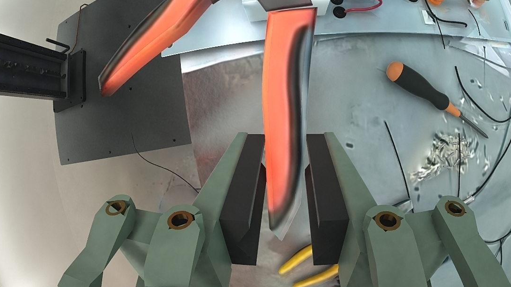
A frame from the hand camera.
**Question:** how do i move the hand so it points straight at the yellow handled pliers at column 298, row 286, left/right and up/down
Reply in plain English.
**Answer:** 0.014 m to the right and 0.213 m down in the gripper frame.

**Question:** Would the hand remain short of the yellow handled pliers at column 298, row 286 following a 0.02 m forward move along its axis?
**Answer:** yes

